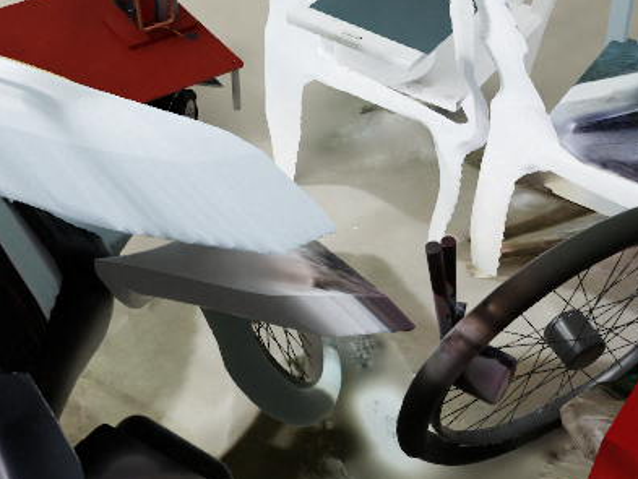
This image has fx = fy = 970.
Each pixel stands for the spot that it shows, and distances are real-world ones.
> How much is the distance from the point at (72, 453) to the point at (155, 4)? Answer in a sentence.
The real-world distance between the point at (72, 453) and the point at (155, 4) is approximately 1.45m.
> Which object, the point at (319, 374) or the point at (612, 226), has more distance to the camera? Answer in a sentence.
From the camera's viewpoint, the farther of the point at (319, 374) and the point at (612, 226) is the point at (319, 374).
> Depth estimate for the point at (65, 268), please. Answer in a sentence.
From the look of it, the point at (65, 268) is 1.43m from the camera.
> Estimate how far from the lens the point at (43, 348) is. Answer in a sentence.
Along the camera's viewing axis, the point at (43, 348) is 1.41m out.
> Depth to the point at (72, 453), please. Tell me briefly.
The point at (72, 453) lies at roughly 1.21m from the camera.
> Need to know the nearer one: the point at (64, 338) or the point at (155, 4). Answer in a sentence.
Of the point at (64, 338) and the point at (155, 4), the camera is closer to the point at (64, 338).
